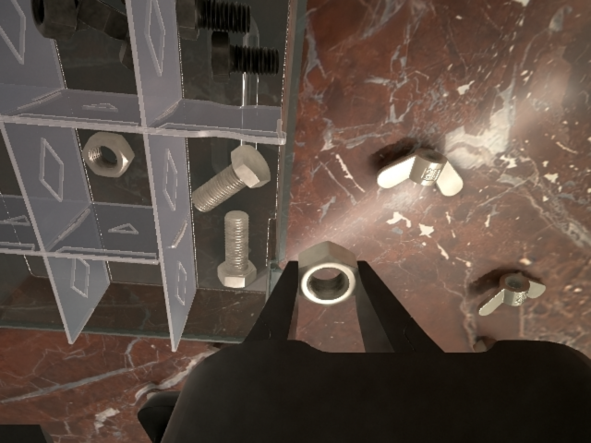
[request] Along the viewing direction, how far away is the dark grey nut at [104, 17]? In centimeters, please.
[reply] approximately 16.2 centimeters
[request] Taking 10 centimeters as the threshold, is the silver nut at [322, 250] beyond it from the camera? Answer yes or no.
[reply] yes
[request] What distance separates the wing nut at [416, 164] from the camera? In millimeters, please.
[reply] approximately 209 millimeters
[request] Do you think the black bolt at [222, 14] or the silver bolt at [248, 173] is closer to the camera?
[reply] the black bolt
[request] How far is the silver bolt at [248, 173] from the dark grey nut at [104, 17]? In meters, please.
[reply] approximately 0.096 meters
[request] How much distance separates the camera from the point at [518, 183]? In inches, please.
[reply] approximately 9.1 inches
